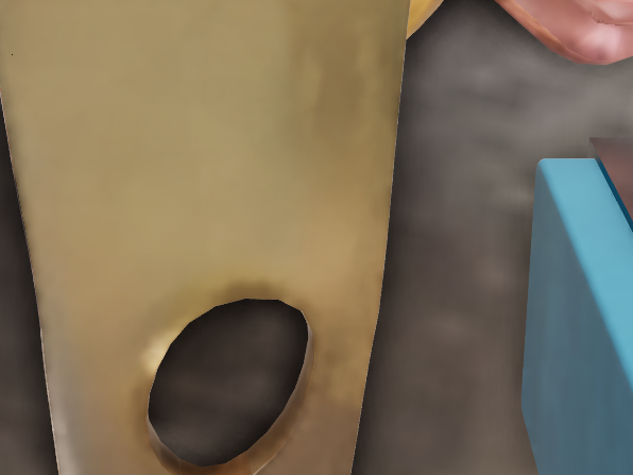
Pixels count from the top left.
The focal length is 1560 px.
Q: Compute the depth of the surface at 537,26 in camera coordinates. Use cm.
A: 8.6 cm
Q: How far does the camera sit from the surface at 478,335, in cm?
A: 10.9 cm
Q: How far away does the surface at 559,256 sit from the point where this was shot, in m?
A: 0.077 m
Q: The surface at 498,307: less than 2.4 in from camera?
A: no
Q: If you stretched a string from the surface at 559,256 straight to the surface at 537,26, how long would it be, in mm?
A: 16 mm
